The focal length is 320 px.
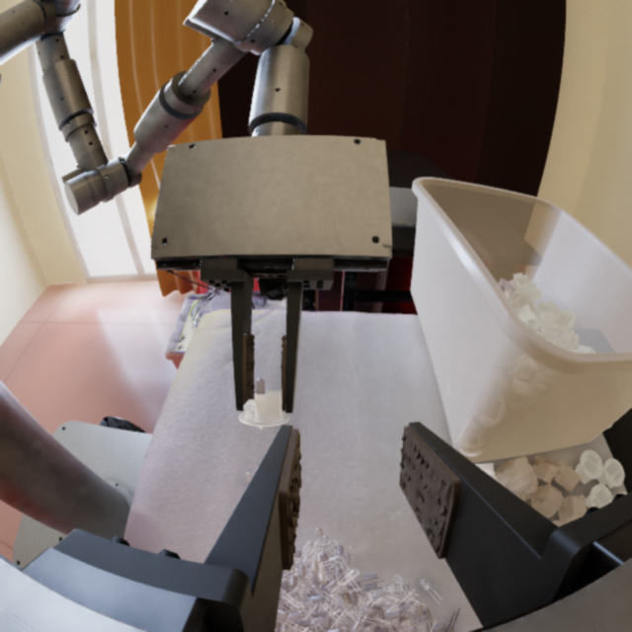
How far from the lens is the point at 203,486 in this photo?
0.669 ft

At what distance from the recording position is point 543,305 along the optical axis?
30.3cm

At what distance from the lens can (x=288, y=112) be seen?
0.610ft

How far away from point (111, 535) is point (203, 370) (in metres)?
0.515

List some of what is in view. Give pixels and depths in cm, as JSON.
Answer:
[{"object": "white plastic cap", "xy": [611, 468], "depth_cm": 17.9}]

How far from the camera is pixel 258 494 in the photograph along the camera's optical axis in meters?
0.057

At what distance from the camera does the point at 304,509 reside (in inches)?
7.71

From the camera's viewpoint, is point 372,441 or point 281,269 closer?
point 281,269

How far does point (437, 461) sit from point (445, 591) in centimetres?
17.2

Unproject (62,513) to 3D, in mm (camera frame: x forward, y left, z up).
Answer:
(328, 414, -322)

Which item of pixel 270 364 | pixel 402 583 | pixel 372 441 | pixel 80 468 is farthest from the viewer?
pixel 80 468

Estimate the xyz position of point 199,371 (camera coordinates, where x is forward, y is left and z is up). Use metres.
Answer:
(0.289, 0.112, -0.054)

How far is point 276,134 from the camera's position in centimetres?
18.6

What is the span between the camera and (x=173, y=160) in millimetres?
180

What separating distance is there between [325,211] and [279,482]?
0.498ft

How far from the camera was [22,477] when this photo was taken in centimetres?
26.2

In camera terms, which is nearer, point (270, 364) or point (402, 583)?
point (402, 583)

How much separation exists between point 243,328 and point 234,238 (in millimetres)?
53
